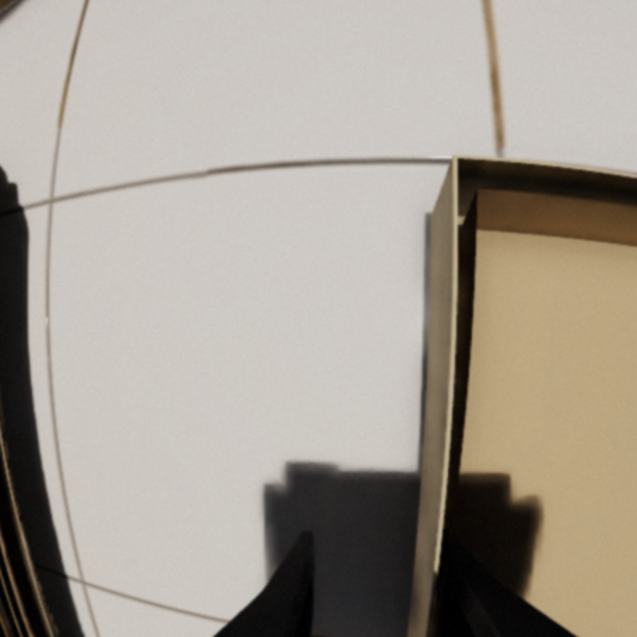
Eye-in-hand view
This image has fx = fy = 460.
1. Test item: indicate whether the spot at column 496, row 520 is located left or right of the gripper.
(a) right (b) left
a
2. what sideways move puts the gripper in line with the spot at column 0, row 636?
(a) left 0.22 m (b) right 0.22 m
a
3. wrist camera: gripper needs up or down to point at the spot at column 0, row 636?
(a) down (b) up
a
4. How far in the gripper's pointing direction does the spot at column 0, row 636 lie beyond the fingertips?
0.01 m
5. how far ahead of the gripper tips is the spot at column 496, row 520 along its axis
0.03 m
